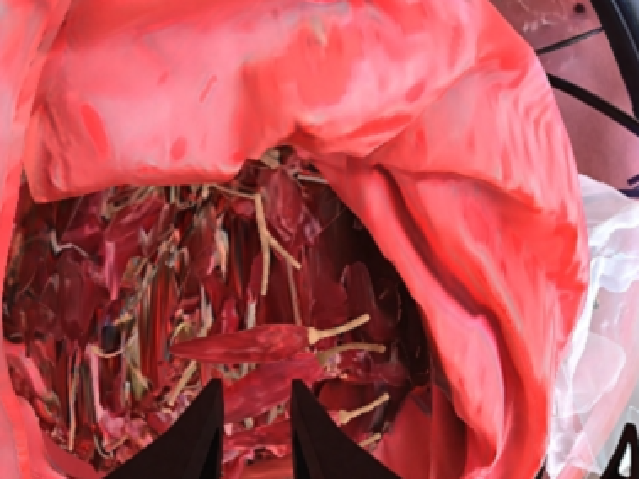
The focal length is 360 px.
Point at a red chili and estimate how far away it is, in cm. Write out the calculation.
Pixel: (216, 349)
Endpoints: (168, 347), (308, 341)
Size in pixels = √((308 − 168)² + (347 − 341)²) = 140 px
Real size ≈ 8.3 cm
Depth = focal length × real size / size in pixels = 360 × 8.3 / 140 = 21.3 cm
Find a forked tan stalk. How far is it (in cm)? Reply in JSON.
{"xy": [275, 245], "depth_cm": 20.3}
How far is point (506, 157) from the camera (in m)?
0.14
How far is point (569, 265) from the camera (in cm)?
17.0
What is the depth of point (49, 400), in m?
0.23
